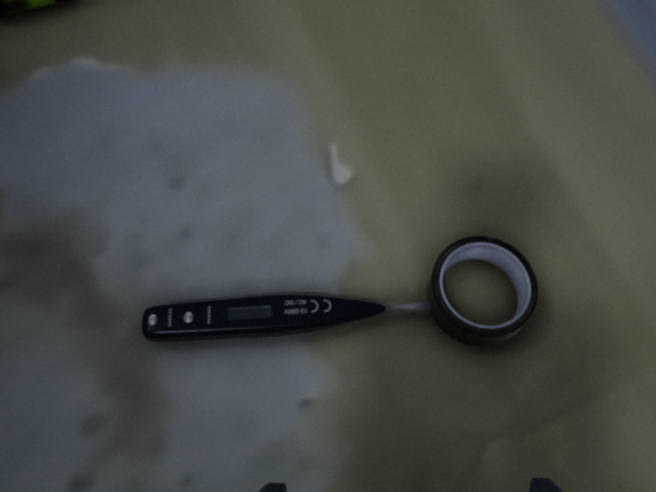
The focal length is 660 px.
axial distance tip to the black voltage tester pen @ x=177, y=327 (centimetres) ... 16.4
end effector tip to the tape roll @ x=452, y=325 distance (centimetres) ... 19.3
tool tip to pixel x=377, y=330 (centimetres) ... 20.0
